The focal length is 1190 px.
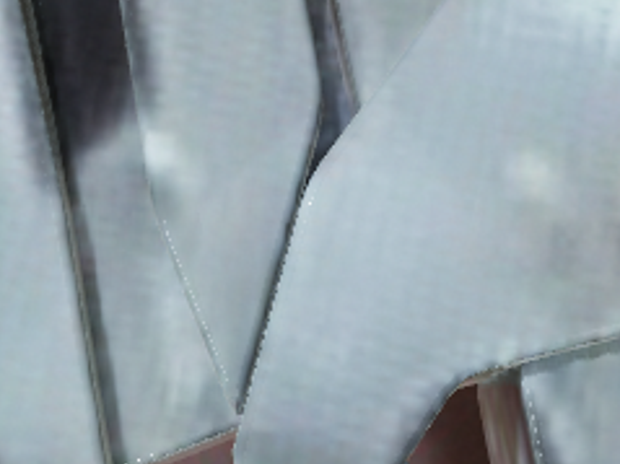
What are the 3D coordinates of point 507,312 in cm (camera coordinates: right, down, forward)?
(1.2, 0.5, 7.1)

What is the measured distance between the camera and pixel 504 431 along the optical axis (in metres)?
0.080

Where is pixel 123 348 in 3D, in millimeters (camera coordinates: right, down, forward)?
(-12, 8, 77)

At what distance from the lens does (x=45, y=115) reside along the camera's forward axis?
78 mm

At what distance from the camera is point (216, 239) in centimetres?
7.6

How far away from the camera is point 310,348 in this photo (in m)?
0.070

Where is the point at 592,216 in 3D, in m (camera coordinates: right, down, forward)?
(0.017, -0.001, 0.072)

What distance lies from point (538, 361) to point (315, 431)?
14 mm

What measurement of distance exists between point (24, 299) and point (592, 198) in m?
0.036

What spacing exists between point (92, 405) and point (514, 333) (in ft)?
0.086

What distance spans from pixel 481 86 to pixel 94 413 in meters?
0.031

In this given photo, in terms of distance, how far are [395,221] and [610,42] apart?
18mm

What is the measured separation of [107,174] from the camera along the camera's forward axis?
0.079 m

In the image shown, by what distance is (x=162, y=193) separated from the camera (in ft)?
0.250

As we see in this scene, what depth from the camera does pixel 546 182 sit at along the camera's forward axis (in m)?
0.073

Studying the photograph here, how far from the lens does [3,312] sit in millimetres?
74

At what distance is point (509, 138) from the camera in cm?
7.3
